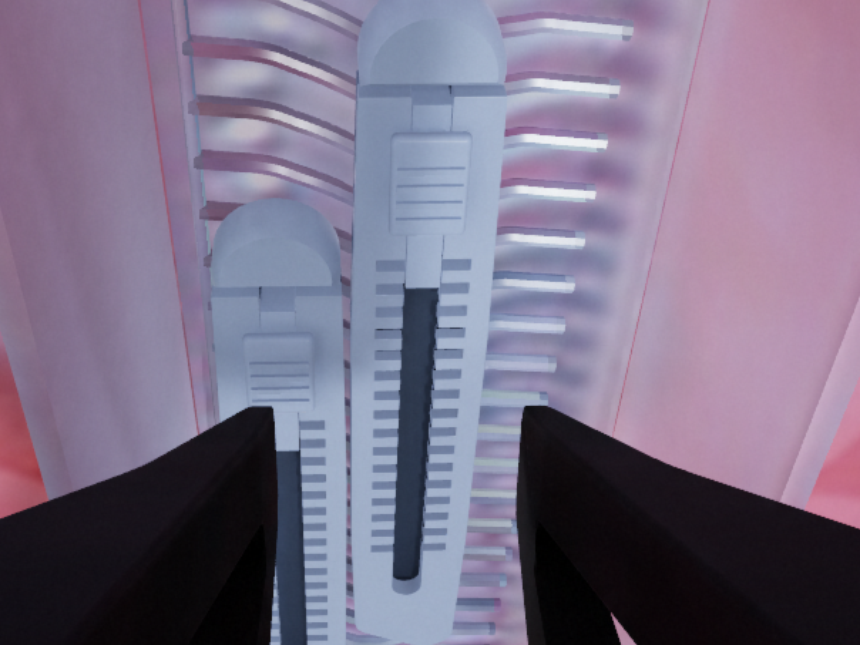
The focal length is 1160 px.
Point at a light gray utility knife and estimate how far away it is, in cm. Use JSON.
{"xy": [416, 318], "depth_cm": 20.2}
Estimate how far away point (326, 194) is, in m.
0.190
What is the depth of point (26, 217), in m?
0.145
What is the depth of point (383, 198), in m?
0.178
